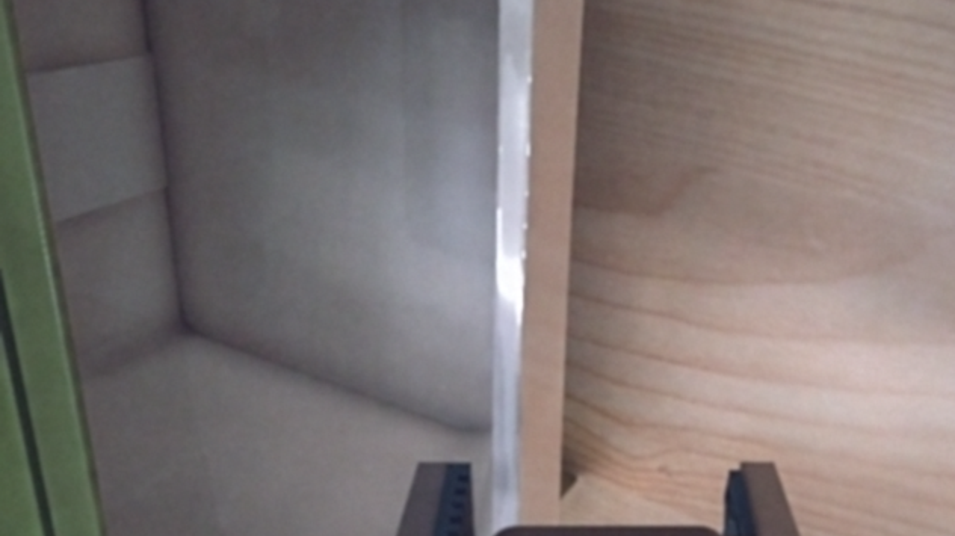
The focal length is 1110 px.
Determine the axial distance between the fingertips and pixel (111, 411). Report lengths in mm.
Estimated 88 millimeters.
Along the gripper's pointing direction, would pixel (135, 46) lie beyond a 220 millimeters advance? Answer yes or no.
No.
Should you shift left or right to be lined up with pixel (111, 411)?
For pixel (111, 411), it's left.
How far to the side of the end effector does pixel (135, 46) lie, in mm?
Approximately 117 millimeters to the left.
